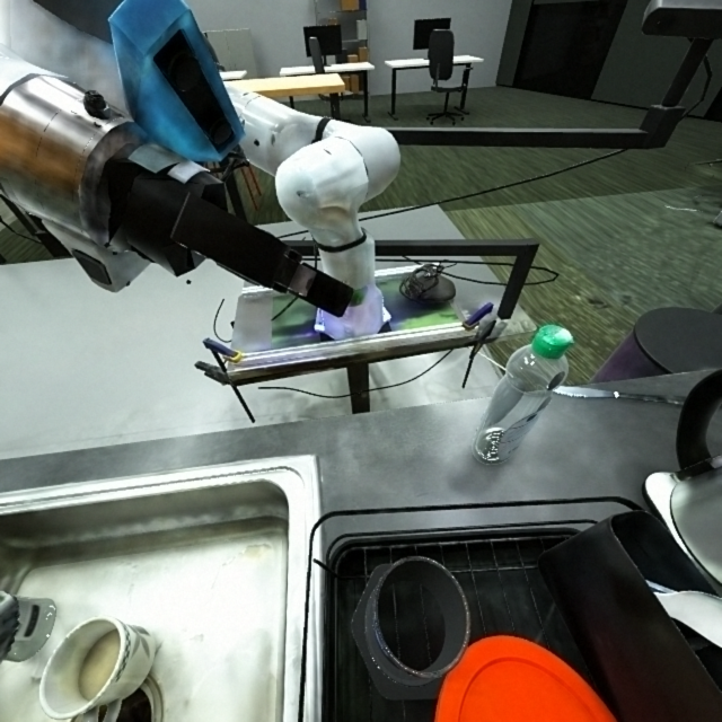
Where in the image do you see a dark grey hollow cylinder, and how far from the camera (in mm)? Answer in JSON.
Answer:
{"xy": [429, 571], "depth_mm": 258}

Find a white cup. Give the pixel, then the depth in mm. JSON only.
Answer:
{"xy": [98, 678], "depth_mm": 387}

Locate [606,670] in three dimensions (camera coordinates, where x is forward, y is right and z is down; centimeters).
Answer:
(25.8, 19.8, 25.0)

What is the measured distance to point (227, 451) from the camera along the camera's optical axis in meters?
0.487

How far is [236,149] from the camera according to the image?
0.304 meters

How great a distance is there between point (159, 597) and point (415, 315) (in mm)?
725

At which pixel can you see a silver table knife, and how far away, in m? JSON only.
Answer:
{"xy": [649, 398], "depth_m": 0.515}

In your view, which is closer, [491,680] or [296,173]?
[491,680]

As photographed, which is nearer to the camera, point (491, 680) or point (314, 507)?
point (491, 680)

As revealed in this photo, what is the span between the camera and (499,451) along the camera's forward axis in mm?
416

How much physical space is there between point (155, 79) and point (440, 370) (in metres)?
1.636

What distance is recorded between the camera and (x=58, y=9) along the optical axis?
0.678 ft

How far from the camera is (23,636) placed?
16.15 inches

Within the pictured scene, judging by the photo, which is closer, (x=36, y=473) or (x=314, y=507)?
(x=314, y=507)

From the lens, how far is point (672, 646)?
0.213 m

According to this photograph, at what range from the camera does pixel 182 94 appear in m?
0.203

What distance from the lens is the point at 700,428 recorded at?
379 millimetres

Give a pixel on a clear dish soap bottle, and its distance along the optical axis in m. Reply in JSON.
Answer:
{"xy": [500, 443], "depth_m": 0.398}

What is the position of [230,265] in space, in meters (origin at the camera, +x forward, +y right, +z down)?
(0.172, -0.070, -0.051)

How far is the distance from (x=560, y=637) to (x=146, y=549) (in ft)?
1.887

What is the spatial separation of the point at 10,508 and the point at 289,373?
1.565 ft

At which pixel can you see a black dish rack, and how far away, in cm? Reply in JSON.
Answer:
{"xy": [385, 547], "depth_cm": 34.8}
